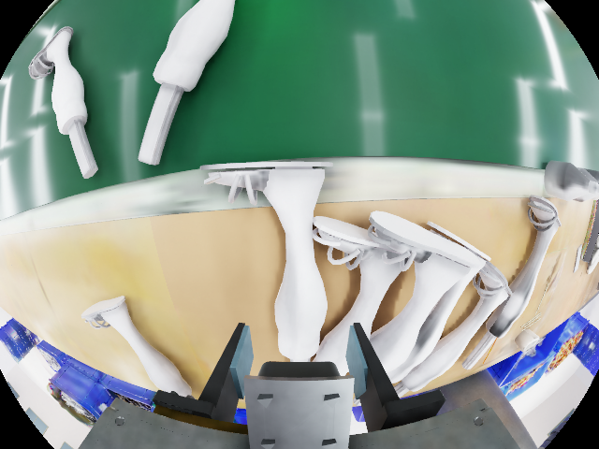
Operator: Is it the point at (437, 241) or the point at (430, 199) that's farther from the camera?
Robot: Probably the point at (430, 199).
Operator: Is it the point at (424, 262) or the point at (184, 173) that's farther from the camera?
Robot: Probably the point at (184, 173).
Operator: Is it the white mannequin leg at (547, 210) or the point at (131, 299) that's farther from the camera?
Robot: Probably the point at (131, 299).
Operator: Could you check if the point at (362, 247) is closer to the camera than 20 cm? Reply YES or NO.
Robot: YES
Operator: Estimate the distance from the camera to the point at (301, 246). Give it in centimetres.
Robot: Depth: 16 cm.
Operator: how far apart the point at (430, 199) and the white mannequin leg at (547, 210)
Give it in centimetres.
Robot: That's roughly 15 cm.
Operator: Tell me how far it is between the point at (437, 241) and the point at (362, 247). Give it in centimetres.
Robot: approx 5 cm
